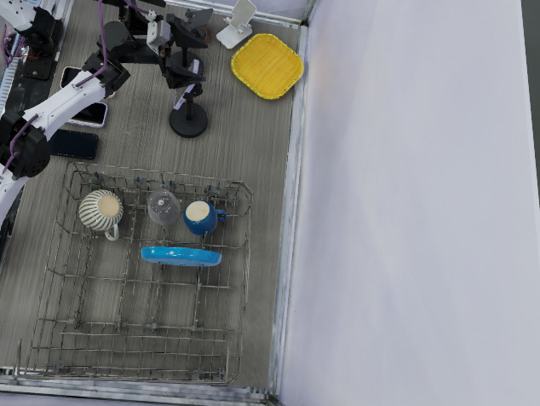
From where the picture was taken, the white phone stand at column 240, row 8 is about 1.41m away.
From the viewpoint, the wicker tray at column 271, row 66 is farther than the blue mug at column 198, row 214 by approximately 0.28m.
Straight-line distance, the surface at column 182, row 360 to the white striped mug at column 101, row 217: 0.42m.
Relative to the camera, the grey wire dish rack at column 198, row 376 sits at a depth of 1.18m.
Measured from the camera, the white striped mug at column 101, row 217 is 1.15m away.
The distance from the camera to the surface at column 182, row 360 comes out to 1.22m.
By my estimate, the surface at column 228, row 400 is 1.26m from the camera.
